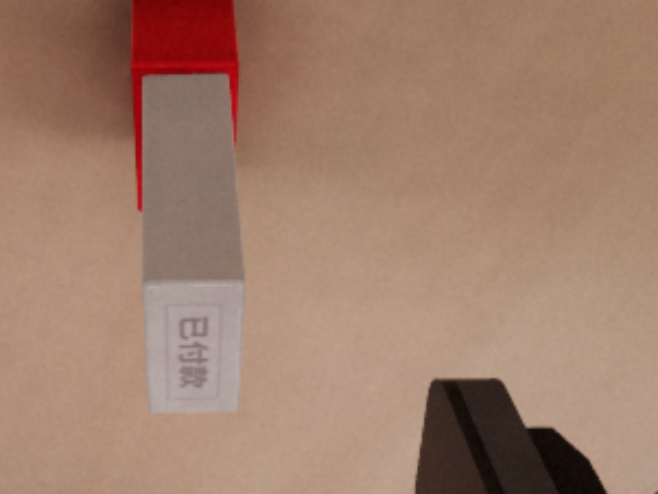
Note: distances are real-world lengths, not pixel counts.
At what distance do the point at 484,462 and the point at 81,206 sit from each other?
14.6 centimetres

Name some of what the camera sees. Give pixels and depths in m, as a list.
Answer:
- small stamp (186, 57): 0.184 m

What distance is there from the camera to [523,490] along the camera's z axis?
0.362ft

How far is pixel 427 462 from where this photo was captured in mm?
130

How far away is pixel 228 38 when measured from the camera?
0.188 m

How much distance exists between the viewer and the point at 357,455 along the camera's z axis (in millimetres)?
333

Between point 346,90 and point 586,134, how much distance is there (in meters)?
0.053

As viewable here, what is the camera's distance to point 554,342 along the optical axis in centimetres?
29.7

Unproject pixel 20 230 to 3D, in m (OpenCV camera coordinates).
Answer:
(-0.069, -0.003, 0.242)

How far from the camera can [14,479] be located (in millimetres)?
327

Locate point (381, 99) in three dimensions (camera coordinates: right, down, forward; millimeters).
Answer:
(10, -30, 224)

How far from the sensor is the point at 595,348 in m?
0.301

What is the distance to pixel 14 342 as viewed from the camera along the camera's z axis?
0.274 m

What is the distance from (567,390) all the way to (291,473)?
0.083 m
